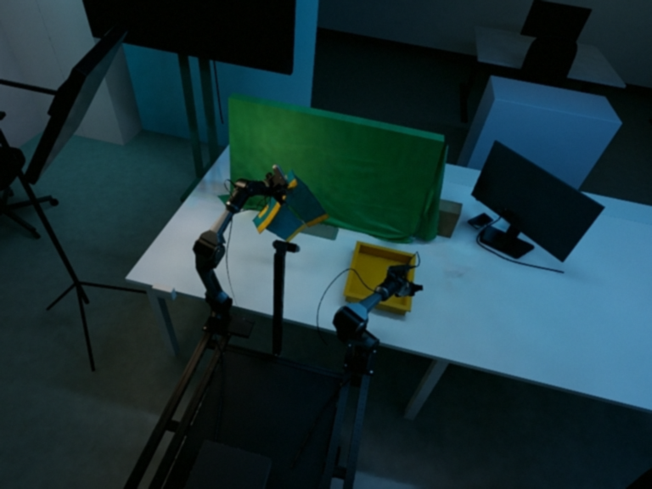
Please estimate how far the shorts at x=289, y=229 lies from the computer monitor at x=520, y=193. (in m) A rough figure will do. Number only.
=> 1.2
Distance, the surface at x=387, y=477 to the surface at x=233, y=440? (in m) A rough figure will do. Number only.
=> 1.0
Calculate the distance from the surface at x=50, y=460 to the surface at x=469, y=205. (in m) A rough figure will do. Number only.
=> 2.6
